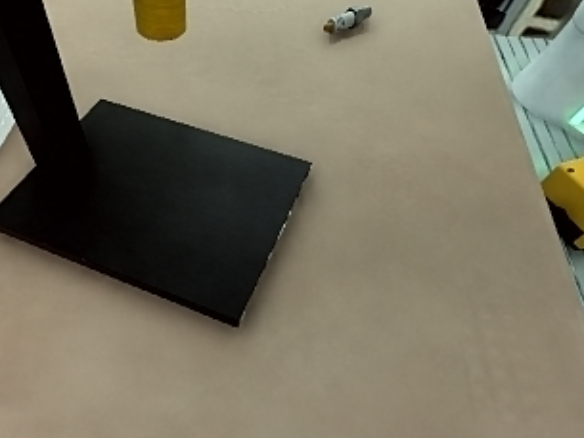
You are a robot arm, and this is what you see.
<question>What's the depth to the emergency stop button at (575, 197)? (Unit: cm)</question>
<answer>47.7 centimeters.</answer>
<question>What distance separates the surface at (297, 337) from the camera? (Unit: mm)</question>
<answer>The depth is 215 millimeters.</answer>
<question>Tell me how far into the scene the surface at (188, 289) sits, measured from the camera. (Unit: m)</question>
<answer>It's 0.209 meters away.</answer>
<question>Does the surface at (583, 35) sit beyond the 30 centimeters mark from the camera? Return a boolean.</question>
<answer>true</answer>
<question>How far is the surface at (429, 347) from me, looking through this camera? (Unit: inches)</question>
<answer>Depth: 9.0 inches.</answer>
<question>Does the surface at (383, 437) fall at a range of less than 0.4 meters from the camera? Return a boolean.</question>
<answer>true</answer>
